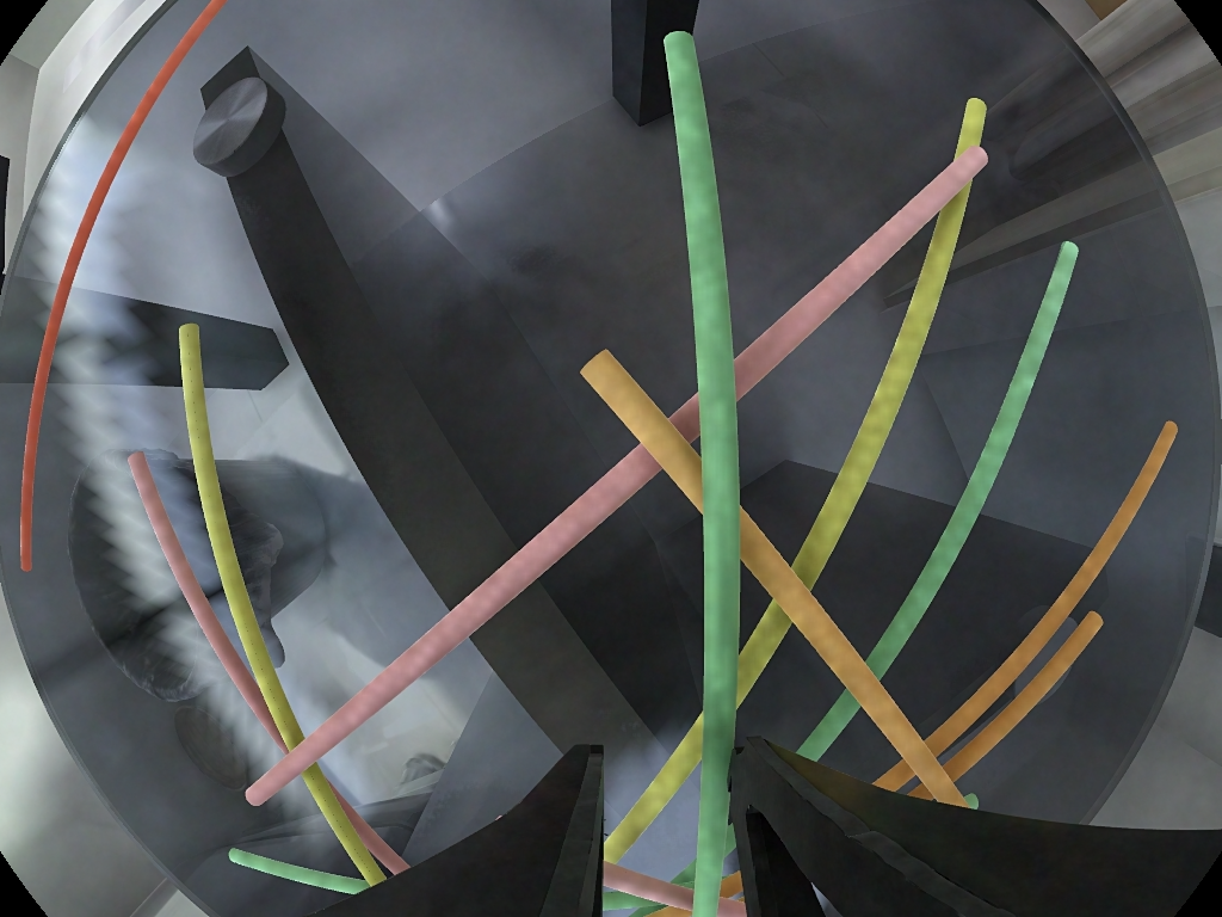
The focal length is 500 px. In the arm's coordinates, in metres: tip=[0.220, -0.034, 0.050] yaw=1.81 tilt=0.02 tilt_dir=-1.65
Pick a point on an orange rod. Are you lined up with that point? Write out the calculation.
Orange rod: at (1150, 465)
Spot straight below the gripper: (657, 686)
Error right in the picture ~ 0.163 m
Error up in the picture ~ 0.050 m
Picture right, in the arm's axes = (cos(yaw), sin(yaw)) = (cos(1.81), sin(1.81)) = (-0.237, 0.972)
Picture up, in the arm's axes = (-sin(yaw), cos(yaw)) = (-0.972, -0.237)
Move = error right * picture right + error up * picture up = 0.163 * (-0.237, 0.972) + 0.050 * (-0.972, -0.237) = (-0.087, 0.147) m
Goal = tip + move = (0.220, -0.034) + (-0.087, 0.147) = (0.133, 0.113) m
Length of the move = sqrt((-0.087)**2 + 0.147**2) = 0.171 m
Lined up (within 0.02 m)? 0.171 >= 0.02, so no
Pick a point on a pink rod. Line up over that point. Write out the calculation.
Pink rod: at (418, 656)
Spot straight below the gripper: (657, 686)
Error right in the picture ~ -0.049 m
Error up in the picture ~ 0.014 m
Picture right, in the arm's axes = (cos(yaw), sin(yaw)) = (cos(1.81), sin(1.81)) = (-0.237, 0.972)
Picture up, in the arm's axes = (-sin(yaw), cos(yaw)) = (-0.972, -0.237)
Move = error right * picture right + error up * picture up = -0.049 * (-0.237, 0.972) + 0.014 * (-0.972, -0.237) = (-0.002, -0.051) m
Goal = tip + move = (0.220, -0.034) + (-0.002, -0.051) = (0.218, -0.085) m
Length of the move = sqrt((-0.002)**2 + (-0.051)**2) = 0.051 m
Lined up to begin with (within 0.02 m)? 0.051 >= 0.02, so no
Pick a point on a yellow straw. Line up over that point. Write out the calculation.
Yellow straw: at (889, 389)
Spot straight below the gripper: (657, 686)
Error right in the picture ~ 0.046 m
Error up in the picture ~ 0.066 m
Picture right, in the arm's axes = (cos(yaw), sin(yaw)) = (cos(1.81), sin(1.81)) = (-0.237, 0.972)
Picture up, in the arm's axes = (-sin(yaw), cos(yaw)) = (-0.972, -0.237)
Move = error right * picture right + error up * picture up = 0.046 * (-0.237, 0.972) + 0.066 * (-0.972, -0.237) = (-0.075, 0.029) m
Goal = tip + move = (0.220, -0.034) + (-0.075, 0.029) = (0.145, -0.005) m
Length of the move = sqrt((-0.075)**2 + 0.029**2) = 0.080 m
Lined up to begin with (within 0.02 m)? 0.080 >= 0.02, so no
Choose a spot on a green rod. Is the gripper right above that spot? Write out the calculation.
Green rod: at (697, 210)
Spot straight below the gripper: (657, 686)
Error right in the picture ~ 0.003 m
Error up in the picture ~ 0.094 m
Picture right, in the arm's axes = (cos(yaw), sin(yaw)) = (cos(1.81), sin(1.81)) = (-0.237, 0.972)
Picture up, in the arm's axes = (-sin(yaw), cos(yaw)) = (-0.972, -0.237)
Move = error right * picture right + error up * picture up = 0.003 * (-0.237, 0.972) + 0.094 * (-0.972, -0.237) = (-0.092, -0.019) m
Goal = tip + move = (0.220, -0.034) + (-0.092, -0.019) = (0.128, -0.053) m
Length of the move = sqrt((-0.092)**2 + (-0.019)**2) = 0.094 m
Lined up (within 0.02 m)? 0.094 >= 0.02, so no
